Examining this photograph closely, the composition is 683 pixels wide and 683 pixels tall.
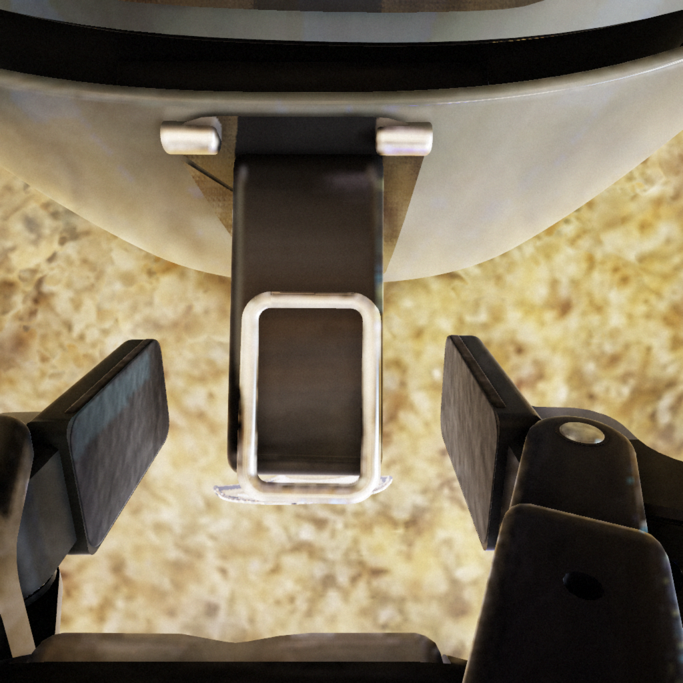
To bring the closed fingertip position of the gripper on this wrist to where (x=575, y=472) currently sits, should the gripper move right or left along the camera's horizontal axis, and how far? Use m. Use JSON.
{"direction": "right", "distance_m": 0.032}

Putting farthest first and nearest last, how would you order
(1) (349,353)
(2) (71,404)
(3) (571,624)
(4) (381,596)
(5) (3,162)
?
(4) (381,596) > (5) (3,162) > (1) (349,353) > (2) (71,404) > (3) (571,624)

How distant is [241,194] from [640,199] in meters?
0.237

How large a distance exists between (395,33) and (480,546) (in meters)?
0.224

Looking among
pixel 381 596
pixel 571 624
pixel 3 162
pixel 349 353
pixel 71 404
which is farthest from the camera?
pixel 381 596

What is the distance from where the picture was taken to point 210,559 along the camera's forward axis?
0.808 feet

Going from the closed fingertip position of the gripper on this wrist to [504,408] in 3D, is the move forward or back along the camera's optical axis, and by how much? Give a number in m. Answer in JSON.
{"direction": "back", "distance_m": 0.041}

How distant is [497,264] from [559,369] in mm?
59

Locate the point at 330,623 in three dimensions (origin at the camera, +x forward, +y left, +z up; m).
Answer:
(0.243, 0.005, -0.130)

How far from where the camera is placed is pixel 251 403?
0.320 ft

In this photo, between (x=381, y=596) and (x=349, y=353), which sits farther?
(x=381, y=596)

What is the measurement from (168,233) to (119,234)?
0.127 ft

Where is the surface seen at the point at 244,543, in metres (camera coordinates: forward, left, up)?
(0.247, 0.045, -0.095)

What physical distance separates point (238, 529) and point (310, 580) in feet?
0.134

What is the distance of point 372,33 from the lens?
0.280ft

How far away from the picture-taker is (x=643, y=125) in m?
0.113

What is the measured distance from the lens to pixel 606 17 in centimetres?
8.6

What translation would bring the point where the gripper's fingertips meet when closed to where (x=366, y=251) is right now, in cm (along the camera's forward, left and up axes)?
(-1.1, -1.3, 2.5)

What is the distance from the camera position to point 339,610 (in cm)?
24.4

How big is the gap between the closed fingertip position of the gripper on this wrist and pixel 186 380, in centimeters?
15.8

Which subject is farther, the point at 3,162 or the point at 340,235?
the point at 3,162

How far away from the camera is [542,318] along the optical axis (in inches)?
10.12

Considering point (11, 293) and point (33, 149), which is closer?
point (33, 149)

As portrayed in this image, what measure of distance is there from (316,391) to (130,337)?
0.187 metres

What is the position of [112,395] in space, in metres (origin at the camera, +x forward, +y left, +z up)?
(0.083, 0.036, -0.008)

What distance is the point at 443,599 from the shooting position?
244mm

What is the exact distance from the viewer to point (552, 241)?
261 mm
